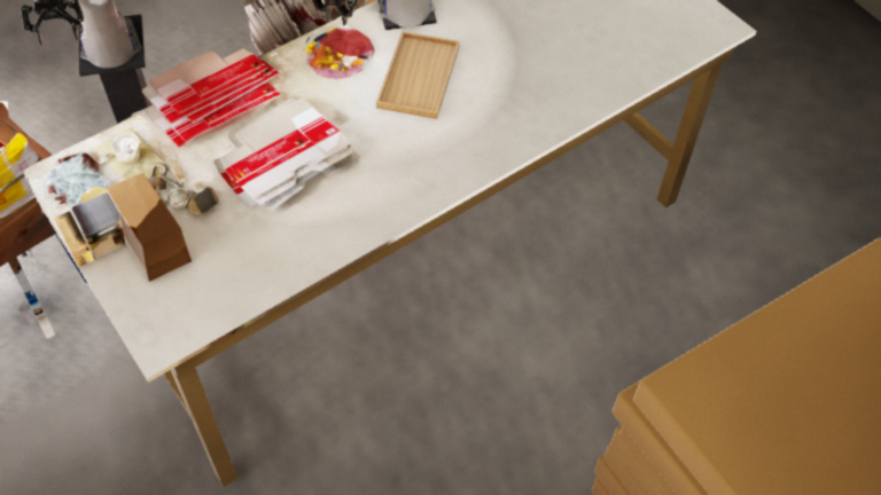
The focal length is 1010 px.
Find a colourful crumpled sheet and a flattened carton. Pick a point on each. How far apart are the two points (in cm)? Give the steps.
Colourful crumpled sheet: pixel (351, 54), depth ≈ 318.4 cm
Flattened carton: pixel (223, 114), depth ≈ 302.4 cm
Offset in the image plane ≈ 42.5 cm
Depth offset = 318.4 - 302.4 = 16.0 cm
Total distance = sqrt(offset in the image plane^2 + depth offset^2) = sqrt(42.5^2 + 16.0^2) = 45.4 cm
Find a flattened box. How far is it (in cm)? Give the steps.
Pixel: (287, 138)
Edge pixels: (234, 171), (326, 119)
Apparent size = sqrt((326 - 234)^2 + (171 - 119)^2) = 106 px
Real size ≈ 32.1 cm
Distance from the camera = focal length * real size / apparent size = 1010 * 32.1 / 106 = 305.9 cm
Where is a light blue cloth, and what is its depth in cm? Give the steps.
Pixel: (67, 183)
Edge pixels: (45, 177), (108, 180)
Apparent size = sqrt((108 - 45)^2 + (180 - 177)^2) = 63 px
Real size ≈ 18.1 cm
Distance from the camera = focal length * real size / apparent size = 1010 * 18.1 / 63 = 290.2 cm
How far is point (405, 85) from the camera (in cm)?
312.3
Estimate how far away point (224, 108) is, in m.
3.04
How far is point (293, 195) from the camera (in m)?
2.83
